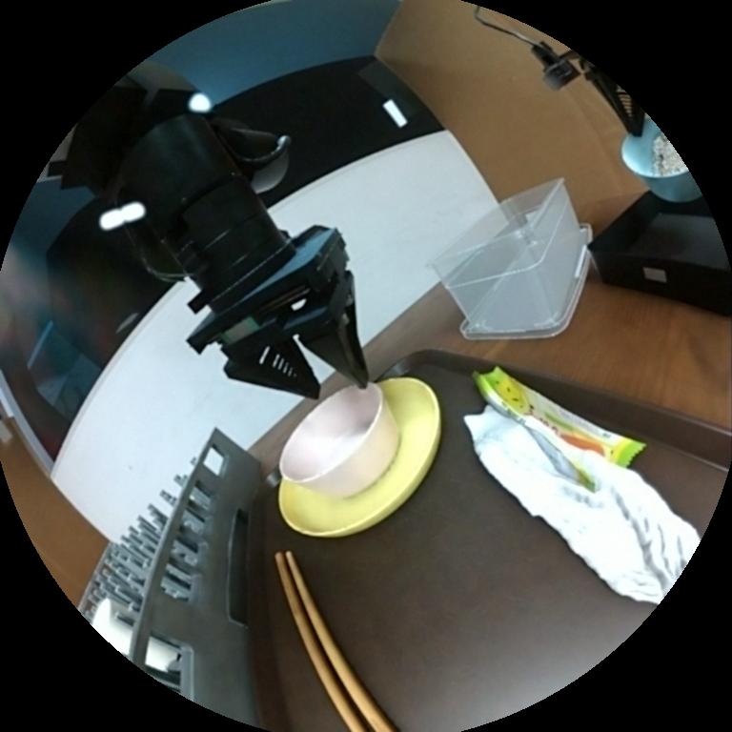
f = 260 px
- The yellow green snack wrapper at 511,393 and the surface at 511,132: which of them is farther from the lens? Tell me briefly.
- The surface at 511,132 sits farther back.
- Find the real distance, not the image one, between the pale pink bowl at 326,462 and the clear plastic bin at 527,235. Tell me briefly.
- Approximately 11.5 inches.
- Who is nearer to the camera, the surface at 424,579 or the surface at 223,152? Tell me briefly.
- The surface at 223,152 is closest.
- What depth does the camera see the white crumpled napkin at 514,457 at? Tell me briefly.
- About 4.9 inches.
- Range to the pale pink bowl at 326,462? Tell me briefly.
- The camera is 10.5 inches from the pale pink bowl at 326,462.
